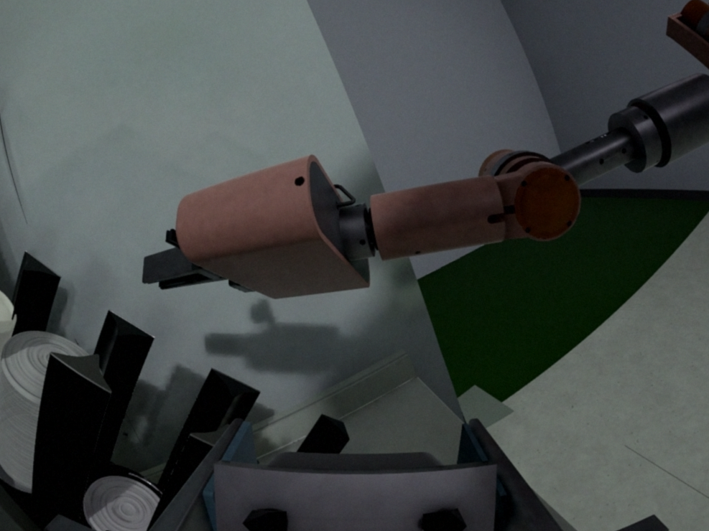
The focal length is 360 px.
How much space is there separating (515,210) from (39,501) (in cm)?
44.6

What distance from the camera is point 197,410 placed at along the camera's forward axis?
11.37 inches

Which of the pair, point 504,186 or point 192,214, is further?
point 504,186

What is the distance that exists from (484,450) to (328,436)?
0.26m

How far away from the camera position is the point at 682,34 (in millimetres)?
201

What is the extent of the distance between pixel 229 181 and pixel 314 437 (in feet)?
0.87

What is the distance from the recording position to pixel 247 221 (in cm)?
17.0

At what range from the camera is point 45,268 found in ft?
0.78

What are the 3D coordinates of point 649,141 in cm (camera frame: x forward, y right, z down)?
(18.6, 21.4, -9.1)

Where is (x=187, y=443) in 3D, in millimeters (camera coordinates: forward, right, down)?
(195, -109, 116)

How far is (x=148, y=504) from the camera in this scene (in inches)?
10.28

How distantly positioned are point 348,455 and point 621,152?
0.28 m

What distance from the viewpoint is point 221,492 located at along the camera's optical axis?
2.8 centimetres

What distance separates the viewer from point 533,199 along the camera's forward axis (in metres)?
0.20

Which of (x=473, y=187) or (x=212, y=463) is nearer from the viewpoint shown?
(x=212, y=463)

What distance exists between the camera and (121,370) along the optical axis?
259mm

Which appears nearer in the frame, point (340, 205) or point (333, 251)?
point (333, 251)

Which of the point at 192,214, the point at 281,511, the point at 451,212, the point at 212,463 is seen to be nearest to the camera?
the point at 281,511

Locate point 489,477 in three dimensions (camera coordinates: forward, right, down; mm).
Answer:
(28, 13, 20)

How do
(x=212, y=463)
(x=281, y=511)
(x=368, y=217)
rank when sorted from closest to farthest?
(x=281, y=511)
(x=212, y=463)
(x=368, y=217)

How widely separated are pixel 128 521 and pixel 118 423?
10.0cm

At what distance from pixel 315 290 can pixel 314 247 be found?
0.317 ft

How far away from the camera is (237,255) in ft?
0.61
